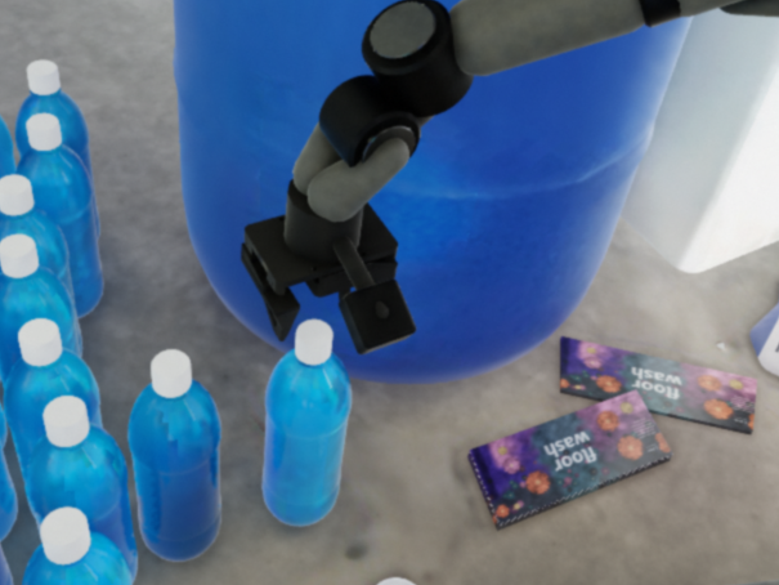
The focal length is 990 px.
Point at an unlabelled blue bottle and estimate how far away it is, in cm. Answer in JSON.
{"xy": [305, 409], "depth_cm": 83.7}
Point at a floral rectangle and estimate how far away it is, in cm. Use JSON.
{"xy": [607, 454], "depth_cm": 107.5}
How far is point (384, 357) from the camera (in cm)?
103.4
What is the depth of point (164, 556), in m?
0.911
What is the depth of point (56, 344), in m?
0.784
